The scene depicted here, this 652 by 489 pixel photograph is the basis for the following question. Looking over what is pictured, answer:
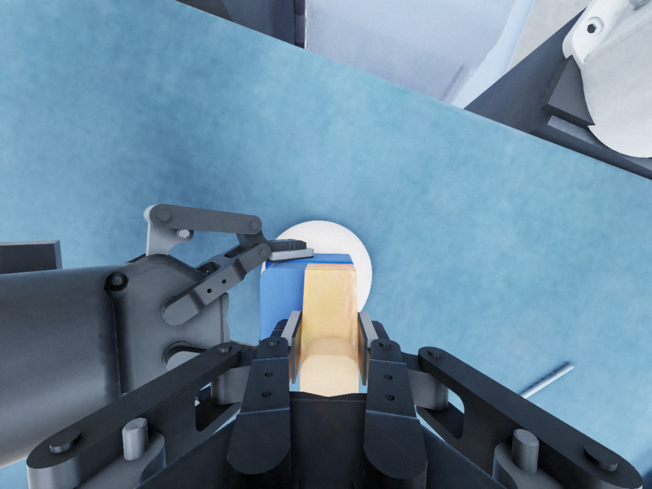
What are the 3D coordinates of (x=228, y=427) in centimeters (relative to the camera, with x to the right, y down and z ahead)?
(-2.5, 4.7, 6.5)

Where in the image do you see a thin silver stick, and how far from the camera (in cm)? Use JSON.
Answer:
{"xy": [543, 382], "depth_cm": 27.7}

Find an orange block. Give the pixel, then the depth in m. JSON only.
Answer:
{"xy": [336, 311], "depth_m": 0.142}

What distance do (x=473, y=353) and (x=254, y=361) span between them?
28.0cm

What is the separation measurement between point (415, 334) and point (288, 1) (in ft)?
1.737

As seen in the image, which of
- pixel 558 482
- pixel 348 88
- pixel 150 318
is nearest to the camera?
pixel 558 482

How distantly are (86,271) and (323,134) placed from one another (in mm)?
216

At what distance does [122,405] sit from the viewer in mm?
71

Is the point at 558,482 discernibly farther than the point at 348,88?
No

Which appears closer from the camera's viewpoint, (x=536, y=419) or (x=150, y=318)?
(x=536, y=419)

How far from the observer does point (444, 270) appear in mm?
270

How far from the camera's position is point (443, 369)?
0.090 metres

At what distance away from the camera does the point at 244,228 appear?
156 mm

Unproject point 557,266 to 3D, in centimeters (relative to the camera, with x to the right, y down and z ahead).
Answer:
(24.1, 2.3, 26.7)

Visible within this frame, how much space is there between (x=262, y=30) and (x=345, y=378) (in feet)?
1.518

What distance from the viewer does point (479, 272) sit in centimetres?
27.0

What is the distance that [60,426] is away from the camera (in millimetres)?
94

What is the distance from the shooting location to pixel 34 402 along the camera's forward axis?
3.43 inches

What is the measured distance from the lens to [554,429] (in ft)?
0.212
